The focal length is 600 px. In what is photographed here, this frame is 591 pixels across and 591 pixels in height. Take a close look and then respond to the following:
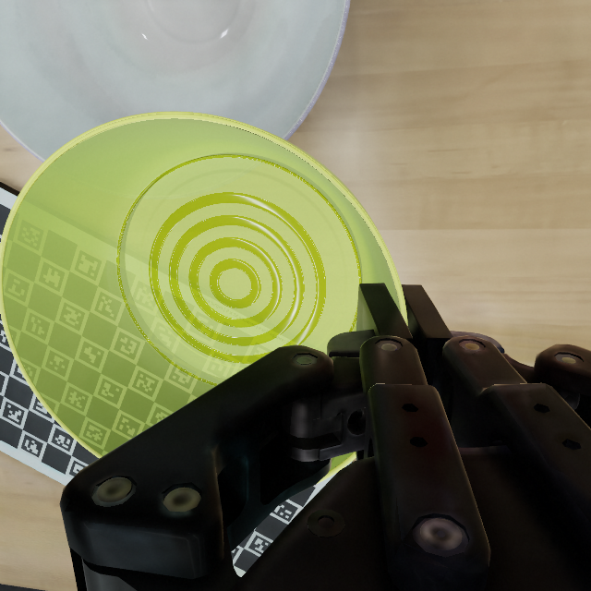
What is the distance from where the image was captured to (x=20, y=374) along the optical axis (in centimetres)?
41.3

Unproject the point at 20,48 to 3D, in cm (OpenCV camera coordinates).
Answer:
(-12.6, -11.3, 27.7)

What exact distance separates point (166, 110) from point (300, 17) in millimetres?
80

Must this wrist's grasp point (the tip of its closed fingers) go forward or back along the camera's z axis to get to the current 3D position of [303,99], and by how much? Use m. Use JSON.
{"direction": "forward", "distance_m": 0.067}

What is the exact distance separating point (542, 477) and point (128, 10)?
0.29 meters

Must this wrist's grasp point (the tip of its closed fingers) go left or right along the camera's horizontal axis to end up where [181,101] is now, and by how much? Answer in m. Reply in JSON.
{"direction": "left", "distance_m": 0.082}

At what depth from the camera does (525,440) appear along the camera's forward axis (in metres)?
0.09

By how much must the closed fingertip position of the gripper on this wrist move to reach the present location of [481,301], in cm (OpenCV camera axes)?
(7.4, -0.3, 15.3)

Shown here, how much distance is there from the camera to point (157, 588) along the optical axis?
0.08 meters

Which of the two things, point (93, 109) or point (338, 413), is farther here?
point (93, 109)

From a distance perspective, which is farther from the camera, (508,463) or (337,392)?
(337,392)

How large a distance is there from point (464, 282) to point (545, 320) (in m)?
0.05

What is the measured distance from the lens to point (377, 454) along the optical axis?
0.09 metres

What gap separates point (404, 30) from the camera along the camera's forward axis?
0.28 metres

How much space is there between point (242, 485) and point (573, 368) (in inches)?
2.69

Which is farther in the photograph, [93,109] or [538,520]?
[93,109]

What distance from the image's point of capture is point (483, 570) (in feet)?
0.23

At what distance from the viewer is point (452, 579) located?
6.8 cm

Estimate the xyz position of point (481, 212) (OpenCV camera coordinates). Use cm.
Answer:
(9.5, -4.2, 30.9)

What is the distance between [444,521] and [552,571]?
0.01 metres

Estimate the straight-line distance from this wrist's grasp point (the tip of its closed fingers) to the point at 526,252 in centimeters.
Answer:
16.8

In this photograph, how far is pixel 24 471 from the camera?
1.509 feet

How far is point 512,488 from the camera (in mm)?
90

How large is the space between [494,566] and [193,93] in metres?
0.27

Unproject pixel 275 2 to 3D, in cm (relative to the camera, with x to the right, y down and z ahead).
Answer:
(-0.9, -13.4, 27.6)

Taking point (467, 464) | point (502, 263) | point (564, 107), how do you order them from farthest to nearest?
point (502, 263), point (564, 107), point (467, 464)

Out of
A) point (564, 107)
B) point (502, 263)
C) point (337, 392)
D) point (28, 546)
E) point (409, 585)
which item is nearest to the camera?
point (409, 585)
